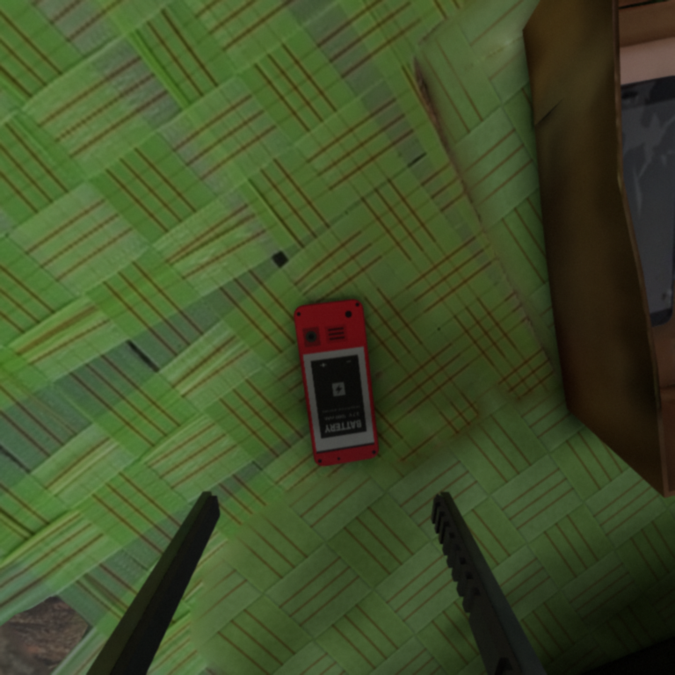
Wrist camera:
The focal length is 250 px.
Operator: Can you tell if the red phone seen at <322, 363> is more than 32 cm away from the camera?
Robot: No
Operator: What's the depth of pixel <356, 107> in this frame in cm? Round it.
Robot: 16 cm
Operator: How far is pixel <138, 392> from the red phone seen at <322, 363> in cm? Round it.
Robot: 13 cm
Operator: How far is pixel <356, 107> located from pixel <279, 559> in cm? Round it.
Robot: 33 cm
